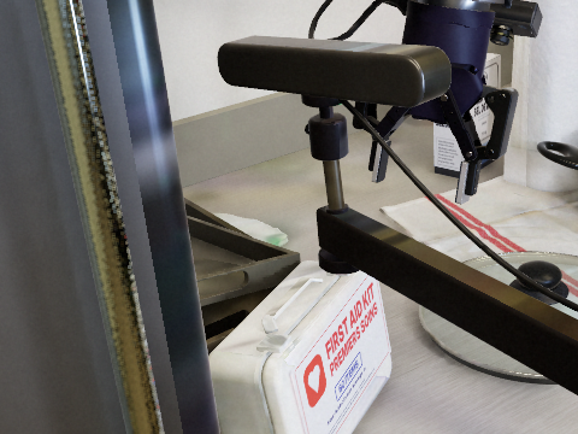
Prompt: For my depth test, please say which of the surface at [106, 271] and the surface at [246, 279] is the farther object.
Response: The surface at [246, 279]

Prompt: I want to know how far the surface at [444, 86] is from the camera. I need it in centimeters.
Response: Approximately 49.9 cm

Prompt: Would you say the surface at [113, 327] or the surface at [340, 221] is farther from the camera?
Response: The surface at [340, 221]

Prompt: What's the camera depth reading for the surface at [379, 362], in centimeters?
Response: Approximately 82.1 cm

Prompt: How far does the camera sit from the surface at [336, 94], in centimeters?
Response: Approximately 53.0 cm

Prompt: How far off is the surface at [340, 221] from the surface at [113, 327], in centimeters?
Response: Approximately 19.9 cm

